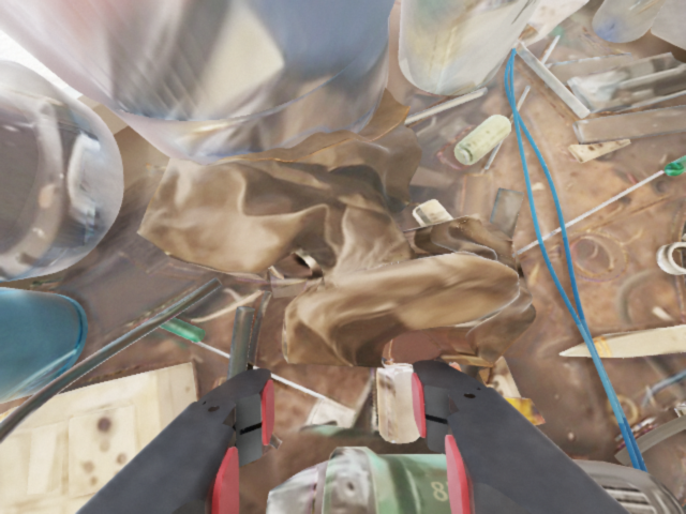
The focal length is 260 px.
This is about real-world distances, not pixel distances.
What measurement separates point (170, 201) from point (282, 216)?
11.6 centimetres

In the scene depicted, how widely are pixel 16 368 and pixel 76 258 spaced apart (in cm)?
9.9

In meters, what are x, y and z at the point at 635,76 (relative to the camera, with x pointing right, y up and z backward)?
(0.283, 0.175, -0.253)

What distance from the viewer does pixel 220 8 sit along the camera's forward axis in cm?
12.6

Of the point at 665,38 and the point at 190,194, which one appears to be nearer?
the point at 190,194

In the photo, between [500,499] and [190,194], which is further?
[190,194]

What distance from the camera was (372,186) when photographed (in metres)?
0.214

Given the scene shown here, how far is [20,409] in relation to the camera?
6.76 inches

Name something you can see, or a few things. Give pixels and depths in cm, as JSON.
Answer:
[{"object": "brown rag", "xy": [389, 285], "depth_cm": 17.1}, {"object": "long flat bar", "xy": [666, 118], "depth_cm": 25.4}, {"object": "small green screwdriver", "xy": [192, 332], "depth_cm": 24.1}]

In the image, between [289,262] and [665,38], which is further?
[665,38]

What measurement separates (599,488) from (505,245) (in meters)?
0.159

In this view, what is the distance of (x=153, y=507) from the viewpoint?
0.080 metres

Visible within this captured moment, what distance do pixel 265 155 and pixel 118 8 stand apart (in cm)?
11.5

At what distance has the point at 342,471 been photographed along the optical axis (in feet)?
0.561

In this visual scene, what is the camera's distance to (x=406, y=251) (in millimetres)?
203

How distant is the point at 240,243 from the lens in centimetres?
22.5

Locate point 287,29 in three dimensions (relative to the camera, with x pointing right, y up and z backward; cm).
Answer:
(-3.1, 12.7, -14.5)

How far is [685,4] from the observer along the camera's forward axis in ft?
0.751
